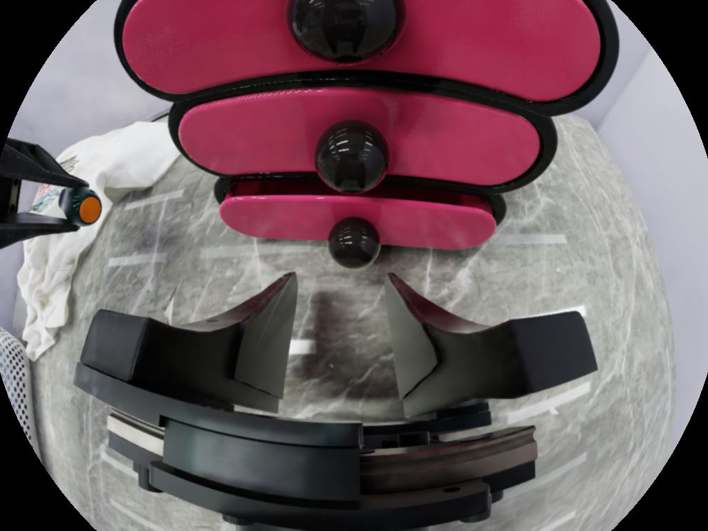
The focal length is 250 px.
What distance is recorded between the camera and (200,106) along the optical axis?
0.266ft

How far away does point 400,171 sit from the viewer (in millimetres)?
120

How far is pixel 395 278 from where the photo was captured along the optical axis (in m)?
0.135

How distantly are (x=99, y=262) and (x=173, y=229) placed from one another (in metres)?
0.126

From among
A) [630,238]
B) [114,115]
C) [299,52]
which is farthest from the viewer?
[114,115]

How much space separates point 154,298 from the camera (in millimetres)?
173

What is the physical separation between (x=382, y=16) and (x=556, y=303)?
0.227m

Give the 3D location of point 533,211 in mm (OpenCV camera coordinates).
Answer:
(170, -52, 197)

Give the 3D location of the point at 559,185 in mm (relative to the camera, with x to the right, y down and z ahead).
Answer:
(228, -89, 210)

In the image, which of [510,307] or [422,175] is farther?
[510,307]

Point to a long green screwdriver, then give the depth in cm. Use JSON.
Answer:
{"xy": [88, 205], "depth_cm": 9.4}

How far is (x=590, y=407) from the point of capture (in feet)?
0.427

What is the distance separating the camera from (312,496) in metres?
0.022

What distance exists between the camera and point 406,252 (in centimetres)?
18.4

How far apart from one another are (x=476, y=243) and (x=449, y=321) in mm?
101

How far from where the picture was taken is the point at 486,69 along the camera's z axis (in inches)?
2.40

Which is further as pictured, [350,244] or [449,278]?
[449,278]

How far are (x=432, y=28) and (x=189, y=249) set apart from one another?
22.3 cm
